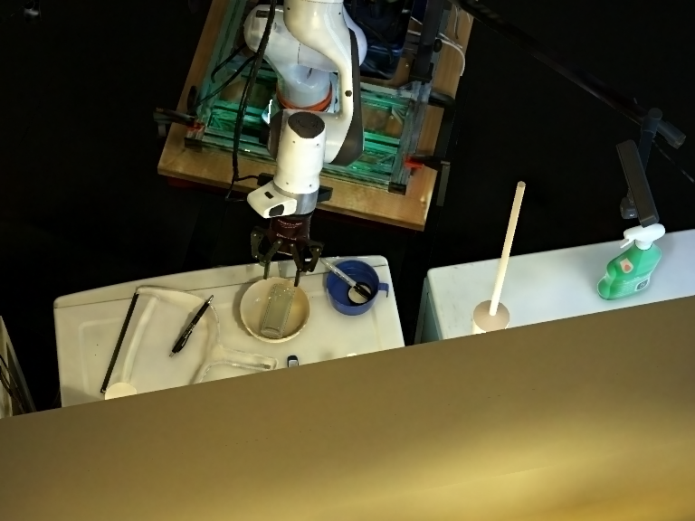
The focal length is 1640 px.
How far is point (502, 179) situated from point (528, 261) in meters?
1.241

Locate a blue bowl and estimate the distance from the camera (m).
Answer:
(359,272), 3.334 m

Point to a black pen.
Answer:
[176,346]

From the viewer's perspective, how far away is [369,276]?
3322 millimetres

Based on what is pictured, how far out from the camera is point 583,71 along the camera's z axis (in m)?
3.313

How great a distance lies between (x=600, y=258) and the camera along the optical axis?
347.3 cm

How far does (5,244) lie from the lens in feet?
14.863

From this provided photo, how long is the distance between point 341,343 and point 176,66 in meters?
1.806

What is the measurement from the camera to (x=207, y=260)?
14.471 feet

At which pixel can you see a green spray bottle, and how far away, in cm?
(633, 274), 334.0 cm

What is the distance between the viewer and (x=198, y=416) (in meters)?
1.633

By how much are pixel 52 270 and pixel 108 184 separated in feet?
1.019

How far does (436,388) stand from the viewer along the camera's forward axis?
5.560 ft

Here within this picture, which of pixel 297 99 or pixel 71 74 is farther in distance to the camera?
pixel 71 74

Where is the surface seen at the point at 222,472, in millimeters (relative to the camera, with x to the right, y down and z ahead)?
(-135, 228, 1767)

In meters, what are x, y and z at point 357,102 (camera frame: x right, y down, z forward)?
(0.020, -0.297, 3.089)

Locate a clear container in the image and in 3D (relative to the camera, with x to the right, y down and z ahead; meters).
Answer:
[271,327], at (-0.148, 0.132, 3.218)

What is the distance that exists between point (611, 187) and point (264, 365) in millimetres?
1754

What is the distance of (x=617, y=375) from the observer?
1.765 m

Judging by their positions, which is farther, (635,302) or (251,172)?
(251,172)

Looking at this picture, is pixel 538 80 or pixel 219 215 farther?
pixel 538 80
